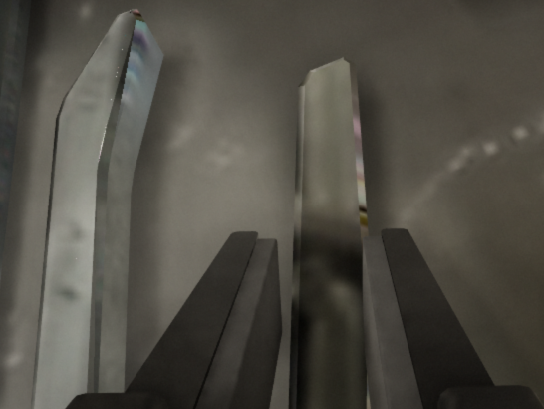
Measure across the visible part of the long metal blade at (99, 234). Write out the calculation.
Actual span ≈ 1.5 cm
Opposite edges: (46, 228), (129, 238)
Span in the image = √((129 - 46)² + (238 - 228)²) = 84 px
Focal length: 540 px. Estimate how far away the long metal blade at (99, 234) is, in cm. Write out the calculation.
Distance from the camera = focal length · actual span / span in the image = 540 · 1.5 / 84 = 9.6 cm
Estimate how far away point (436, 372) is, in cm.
5.0
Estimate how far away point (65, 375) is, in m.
0.087
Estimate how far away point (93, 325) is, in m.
0.089
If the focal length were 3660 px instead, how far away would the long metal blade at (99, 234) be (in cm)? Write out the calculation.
Distance from the camera = focal length · actual span / span in the image = 3660 · 1.5 / 84 = 65.4 cm
